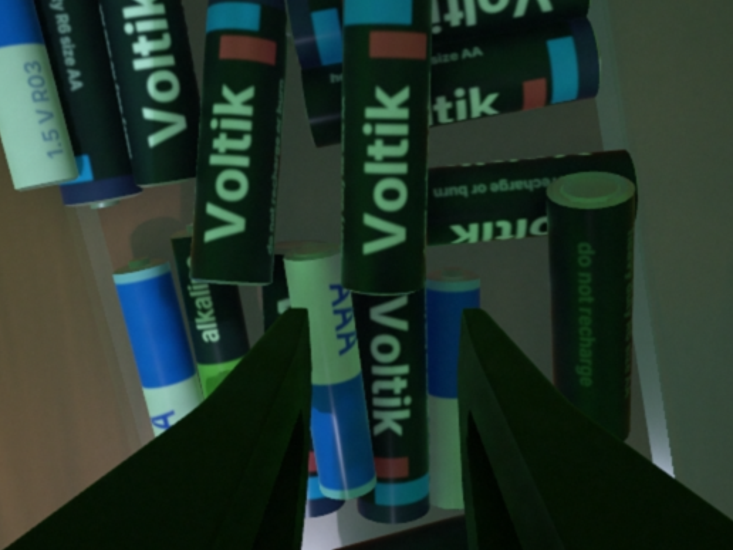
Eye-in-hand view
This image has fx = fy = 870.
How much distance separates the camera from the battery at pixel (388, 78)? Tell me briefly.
13.0 cm.
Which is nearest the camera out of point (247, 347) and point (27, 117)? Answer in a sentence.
Pretty sure it's point (27, 117).
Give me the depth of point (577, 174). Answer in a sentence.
I'd estimate 14.3 cm.
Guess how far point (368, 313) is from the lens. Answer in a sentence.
Its depth is about 15.2 cm.
